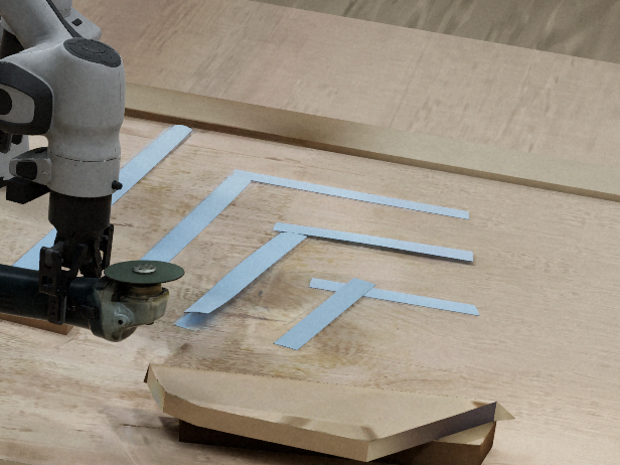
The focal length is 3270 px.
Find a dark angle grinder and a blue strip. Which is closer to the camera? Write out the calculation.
Dark angle grinder: pixel (111, 312), depth: about 396.0 cm
Blue strip: pixel (441, 251), depth: about 479.6 cm
Compare the depths: 396.0 < 479.6
Closer: dark angle grinder
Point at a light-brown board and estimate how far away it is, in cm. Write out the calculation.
Position in the image: (351, 429)
Endpoints: (156, 401), (494, 438)
Span in pixels = sqrt((494 - 156)^2 + (438 - 401)^2) = 340 px
True span: about 42.9 cm
Distance = focal length * true span / span in pixels = 3270 * 42.9 / 340 = 412.6 cm
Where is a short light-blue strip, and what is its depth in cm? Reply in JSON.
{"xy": [314, 327], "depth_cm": 446.8}
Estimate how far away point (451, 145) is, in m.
5.214
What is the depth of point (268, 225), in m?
4.803
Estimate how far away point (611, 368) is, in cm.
450.4
